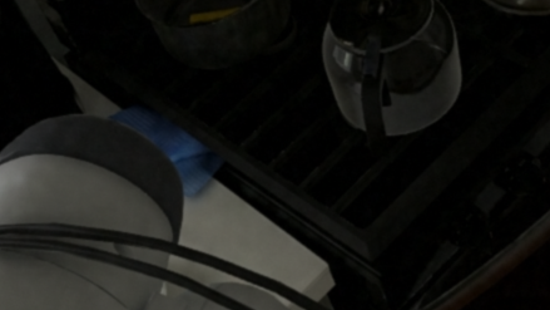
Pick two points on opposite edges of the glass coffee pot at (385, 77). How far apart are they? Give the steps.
Physical span ≈ 15.3 cm
Edge pixels: (334, 95), (449, 15)
Span in the image = √((449 − 334)² + (95 − 15)²) = 140 px
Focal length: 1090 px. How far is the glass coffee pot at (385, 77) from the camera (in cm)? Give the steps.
Distance = focal length × physical span / span in the image = 1090 × 15.3 / 140 = 119.1 cm
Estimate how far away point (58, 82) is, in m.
1.411
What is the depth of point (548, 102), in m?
1.251
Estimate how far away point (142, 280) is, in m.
0.541
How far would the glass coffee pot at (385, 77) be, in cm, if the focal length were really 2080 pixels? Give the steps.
Distance = focal length × physical span / span in the image = 2080 × 15.3 / 140 = 227.3 cm
